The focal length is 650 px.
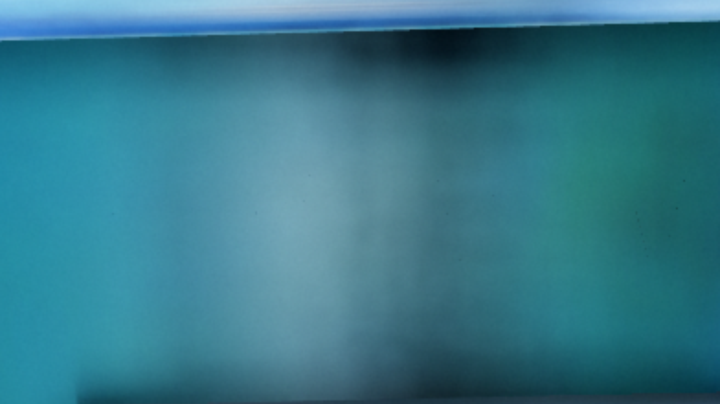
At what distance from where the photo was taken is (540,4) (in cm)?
9.7

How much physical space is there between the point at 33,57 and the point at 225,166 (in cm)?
4.3

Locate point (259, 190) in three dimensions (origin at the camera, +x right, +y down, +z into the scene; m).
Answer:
(-0.020, -0.002, 0.132)

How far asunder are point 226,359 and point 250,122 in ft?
0.16

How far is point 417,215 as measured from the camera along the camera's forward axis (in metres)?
0.13

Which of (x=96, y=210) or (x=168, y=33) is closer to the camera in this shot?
(x=168, y=33)

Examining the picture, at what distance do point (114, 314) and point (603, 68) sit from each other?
0.364 feet

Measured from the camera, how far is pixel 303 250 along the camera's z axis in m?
0.13

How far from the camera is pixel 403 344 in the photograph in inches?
5.23

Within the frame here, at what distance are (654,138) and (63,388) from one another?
0.432 ft

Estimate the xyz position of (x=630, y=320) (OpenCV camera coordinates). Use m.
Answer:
(0.056, 0.025, 0.130)

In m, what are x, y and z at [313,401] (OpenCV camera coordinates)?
(-0.010, 0.041, 0.133)

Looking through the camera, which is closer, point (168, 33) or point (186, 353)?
point (168, 33)

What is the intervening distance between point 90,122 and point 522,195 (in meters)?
0.09

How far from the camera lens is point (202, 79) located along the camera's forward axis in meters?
0.13

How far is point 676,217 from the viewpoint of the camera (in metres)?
0.13

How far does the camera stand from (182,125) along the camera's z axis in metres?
0.13

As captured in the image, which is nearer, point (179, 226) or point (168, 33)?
point (168, 33)

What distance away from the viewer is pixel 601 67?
12.7 centimetres

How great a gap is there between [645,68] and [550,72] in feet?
0.06

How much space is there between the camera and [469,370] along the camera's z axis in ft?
0.43
